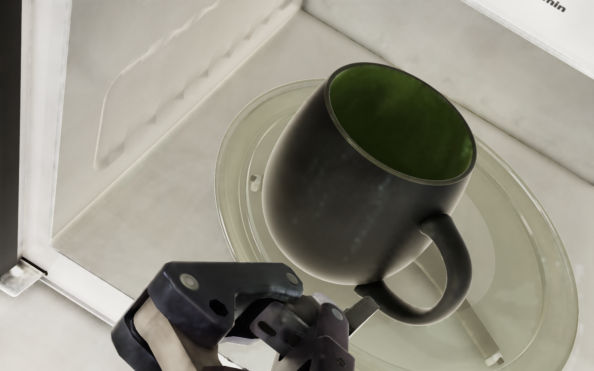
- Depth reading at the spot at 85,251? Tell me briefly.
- Approximately 304 mm.
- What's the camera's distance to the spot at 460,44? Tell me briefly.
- The depth is 502 mm.
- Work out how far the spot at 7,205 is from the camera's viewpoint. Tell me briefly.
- 261 mm.
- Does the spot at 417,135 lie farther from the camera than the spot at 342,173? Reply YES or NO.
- YES
